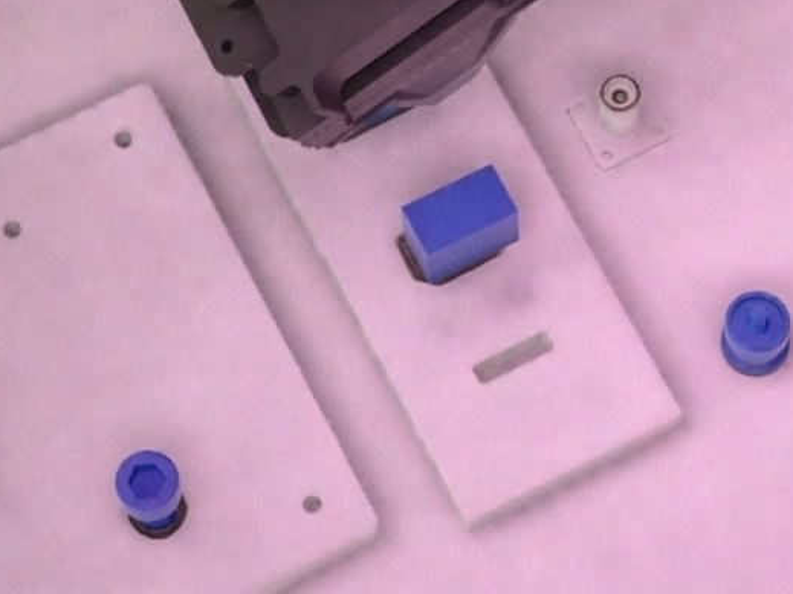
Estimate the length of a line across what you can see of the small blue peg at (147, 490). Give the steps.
Physical size ≈ 1.3 cm
Opposite edges: (116, 490), (181, 490)
Size in pixels = 181 - 116 = 65 px
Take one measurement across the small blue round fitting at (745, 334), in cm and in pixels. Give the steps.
Physical size ≈ 1.5 cm
Opposite edges: (721, 334), (789, 334)
Size in pixels = 789 - 721 = 68 px
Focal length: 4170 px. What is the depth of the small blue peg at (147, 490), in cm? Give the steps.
Depth = focal length * physical size / size in pixels = 4170 * 1.3 / 65 = 83.4 cm
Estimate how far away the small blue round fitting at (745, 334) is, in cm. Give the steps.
Depth = focal length * physical size / size in pixels = 4170 * 1.5 / 68 = 92.0 cm
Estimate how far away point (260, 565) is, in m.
0.845
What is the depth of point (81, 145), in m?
0.882
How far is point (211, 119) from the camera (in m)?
0.893
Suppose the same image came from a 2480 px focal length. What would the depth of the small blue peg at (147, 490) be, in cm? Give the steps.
Depth = focal length * physical size / size in pixels = 2480 * 1.3 / 65 = 49.6 cm
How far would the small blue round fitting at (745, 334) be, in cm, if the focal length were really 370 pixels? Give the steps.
Depth = focal length * physical size / size in pixels = 370 * 1.5 / 68 = 8.2 cm
